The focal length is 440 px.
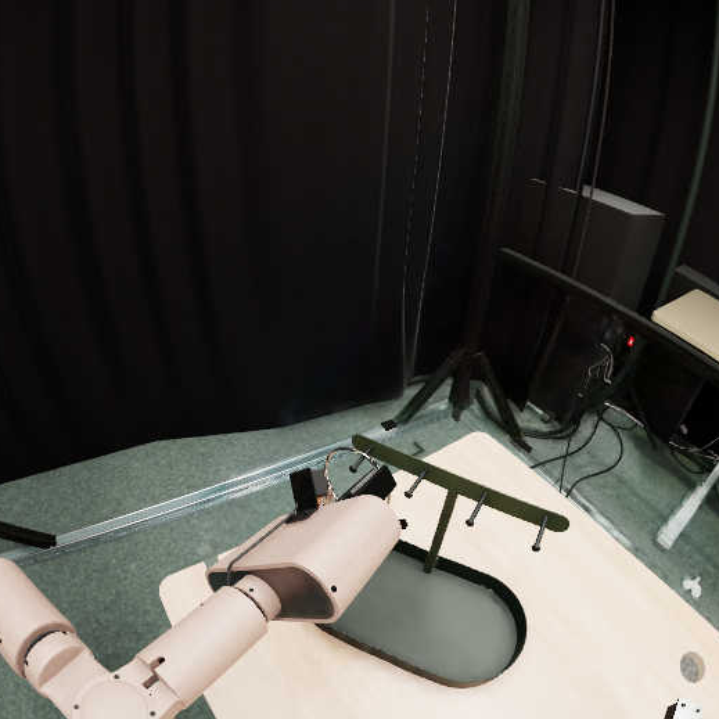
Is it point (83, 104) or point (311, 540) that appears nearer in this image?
point (311, 540)

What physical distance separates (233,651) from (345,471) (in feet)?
4.31

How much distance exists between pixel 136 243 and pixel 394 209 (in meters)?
0.87

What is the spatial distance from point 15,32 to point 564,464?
7.649 feet

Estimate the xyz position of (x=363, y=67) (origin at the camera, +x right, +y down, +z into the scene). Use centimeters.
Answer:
(1.8, -89.4, 113.2)

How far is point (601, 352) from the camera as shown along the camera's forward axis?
1.62 m

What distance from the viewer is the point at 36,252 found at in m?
1.03

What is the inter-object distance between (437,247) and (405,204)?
1.094 feet

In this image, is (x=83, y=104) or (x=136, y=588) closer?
(x=83, y=104)

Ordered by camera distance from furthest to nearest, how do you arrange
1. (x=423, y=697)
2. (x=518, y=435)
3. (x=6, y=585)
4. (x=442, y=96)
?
(x=518, y=435) > (x=442, y=96) > (x=423, y=697) > (x=6, y=585)

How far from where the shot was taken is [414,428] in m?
1.71

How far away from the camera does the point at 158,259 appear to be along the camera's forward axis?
1.23 meters

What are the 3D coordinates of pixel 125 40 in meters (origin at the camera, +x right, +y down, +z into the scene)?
(-0.629, -0.893, 0.860)

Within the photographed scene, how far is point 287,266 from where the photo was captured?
4.511ft

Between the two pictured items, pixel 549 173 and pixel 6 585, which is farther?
pixel 549 173

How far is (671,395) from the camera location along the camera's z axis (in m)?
1.66

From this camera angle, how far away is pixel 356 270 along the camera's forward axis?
1.52 metres

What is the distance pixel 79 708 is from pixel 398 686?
352 mm

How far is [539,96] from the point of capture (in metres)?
1.34

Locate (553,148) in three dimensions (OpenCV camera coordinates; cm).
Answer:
(71.7, -78.8, 138.8)

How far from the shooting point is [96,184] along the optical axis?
103.0cm

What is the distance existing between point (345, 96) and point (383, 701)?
4.726 ft

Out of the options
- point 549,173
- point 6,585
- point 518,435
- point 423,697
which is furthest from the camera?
point 518,435
